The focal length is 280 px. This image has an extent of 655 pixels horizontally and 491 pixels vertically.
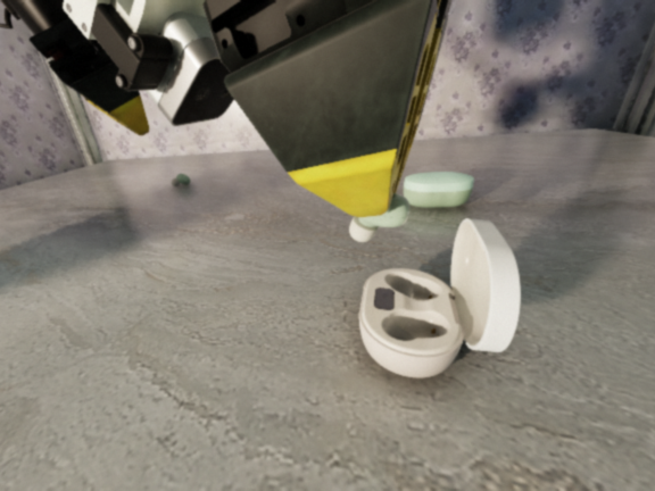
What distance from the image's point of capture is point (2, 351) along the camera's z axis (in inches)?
4.80

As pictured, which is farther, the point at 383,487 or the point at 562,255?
the point at 562,255

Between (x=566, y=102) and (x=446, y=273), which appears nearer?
(x=446, y=273)

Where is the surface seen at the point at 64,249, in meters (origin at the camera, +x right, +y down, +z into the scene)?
(-0.240, 0.003, 0.223)

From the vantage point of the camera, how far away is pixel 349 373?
12.0 centimetres

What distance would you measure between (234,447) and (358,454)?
1.62 inches

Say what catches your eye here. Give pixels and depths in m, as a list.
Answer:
- light green charging case [449, 190]: 0.271 m
- white oval charging case [400, 327]: 0.128 m

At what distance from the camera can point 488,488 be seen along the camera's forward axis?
0.09 metres

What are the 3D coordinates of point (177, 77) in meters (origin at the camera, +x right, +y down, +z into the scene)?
(-0.066, -0.073, 0.114)

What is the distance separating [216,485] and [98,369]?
0.264ft

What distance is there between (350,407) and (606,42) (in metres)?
0.79

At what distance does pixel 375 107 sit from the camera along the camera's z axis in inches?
3.04

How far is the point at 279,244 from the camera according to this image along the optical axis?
0.22m

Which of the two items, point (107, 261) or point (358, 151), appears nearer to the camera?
point (358, 151)

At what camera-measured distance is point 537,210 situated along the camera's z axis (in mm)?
272

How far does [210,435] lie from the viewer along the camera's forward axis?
0.09m

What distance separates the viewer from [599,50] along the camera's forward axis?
58.8 cm

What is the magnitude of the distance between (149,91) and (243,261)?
117mm
